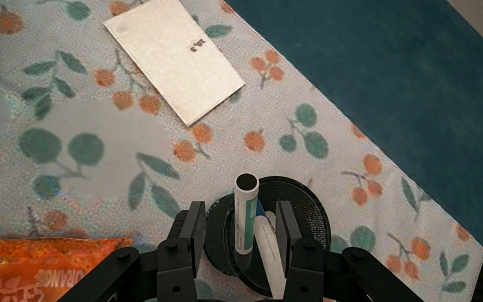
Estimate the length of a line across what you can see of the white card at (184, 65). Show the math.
Actual size: about 14.2 cm
Edge pixels: (136, 6), (216, 105)
Size in the image = sqrt((216 - 136)^2 + (105 - 6)^2) = 127 px
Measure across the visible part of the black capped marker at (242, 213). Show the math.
Actual size: about 1.5 cm
Edge pixels: (234, 213), (255, 213)
Size in the image = 255 - 234 = 21 px
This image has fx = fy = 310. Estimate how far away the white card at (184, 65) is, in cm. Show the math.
Distance from the camera = focal length * actual size / size in the image = 310 * 14.2 / 127 = 34.7 cm
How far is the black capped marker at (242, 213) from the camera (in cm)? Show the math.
Distance from the camera = focal length * actual size / size in the image = 310 * 1.5 / 21 = 22.1 cm
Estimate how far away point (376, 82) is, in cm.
43.9
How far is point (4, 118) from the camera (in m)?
0.28
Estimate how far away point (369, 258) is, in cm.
12.0
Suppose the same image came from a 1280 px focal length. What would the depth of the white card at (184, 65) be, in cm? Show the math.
Distance from the camera = focal length * actual size / size in the image = 1280 * 14.2 / 127 = 143.1 cm
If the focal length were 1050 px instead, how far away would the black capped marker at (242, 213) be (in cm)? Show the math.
Distance from the camera = focal length * actual size / size in the image = 1050 * 1.5 / 21 = 75.0 cm
